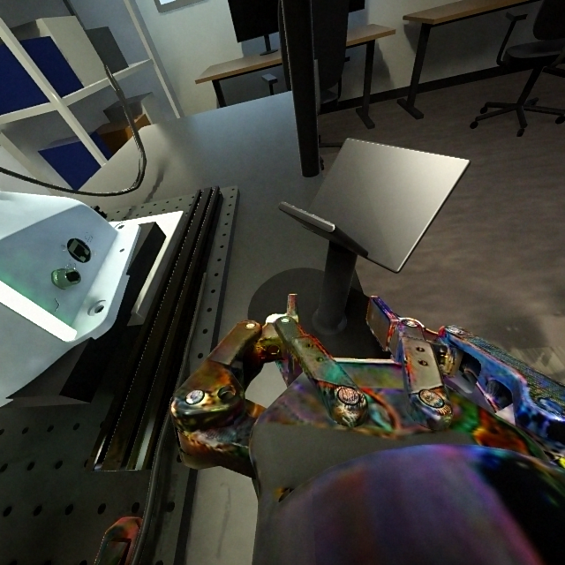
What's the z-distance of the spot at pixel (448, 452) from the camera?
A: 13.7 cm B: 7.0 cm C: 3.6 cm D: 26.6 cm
C: 3.6 cm
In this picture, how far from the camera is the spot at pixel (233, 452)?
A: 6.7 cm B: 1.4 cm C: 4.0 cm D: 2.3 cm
A: 6.7 cm
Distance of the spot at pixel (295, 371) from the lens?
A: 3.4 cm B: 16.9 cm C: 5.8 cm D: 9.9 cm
D: 9.9 cm
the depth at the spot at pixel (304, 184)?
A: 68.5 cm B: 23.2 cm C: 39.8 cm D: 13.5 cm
C: 39.8 cm
